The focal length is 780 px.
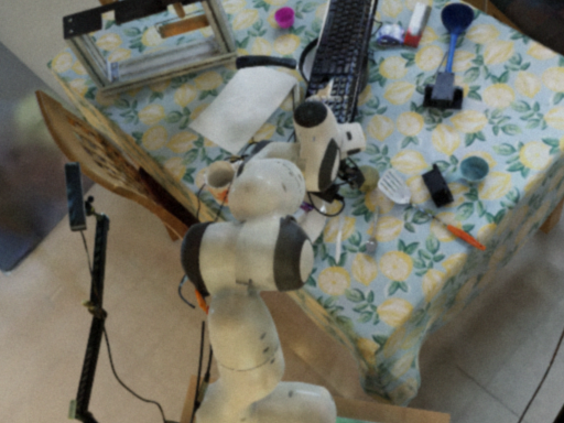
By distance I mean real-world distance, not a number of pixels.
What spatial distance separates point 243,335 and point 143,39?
1406mm

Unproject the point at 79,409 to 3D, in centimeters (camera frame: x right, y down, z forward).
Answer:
(-41.3, 40.4, 159.1)

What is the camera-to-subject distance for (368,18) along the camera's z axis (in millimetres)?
2104

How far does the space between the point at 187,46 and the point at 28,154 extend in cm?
126.3

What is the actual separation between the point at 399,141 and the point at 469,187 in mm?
222

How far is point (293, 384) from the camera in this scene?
4.578ft

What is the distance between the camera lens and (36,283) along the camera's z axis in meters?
2.947

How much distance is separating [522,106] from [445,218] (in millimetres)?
368

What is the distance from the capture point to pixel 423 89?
2084mm

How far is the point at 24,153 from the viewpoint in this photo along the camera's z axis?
323.4cm

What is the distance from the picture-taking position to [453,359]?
2.509 m

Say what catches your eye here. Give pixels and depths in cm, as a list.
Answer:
- white paper (237, 115): 216.7 cm
- blue ladle (463, 14): 213.9 cm
- chair (136, 183): 234.8 cm
- black keyboard (338, 39): 209.1 cm

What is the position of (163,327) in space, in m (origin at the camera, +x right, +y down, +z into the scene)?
(-0.419, 0.411, 2.761)

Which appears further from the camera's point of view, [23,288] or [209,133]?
[23,288]

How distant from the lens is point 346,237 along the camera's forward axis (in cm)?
193.9

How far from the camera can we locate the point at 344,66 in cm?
204.4

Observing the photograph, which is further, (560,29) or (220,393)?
(560,29)

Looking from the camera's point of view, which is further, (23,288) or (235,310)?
(23,288)
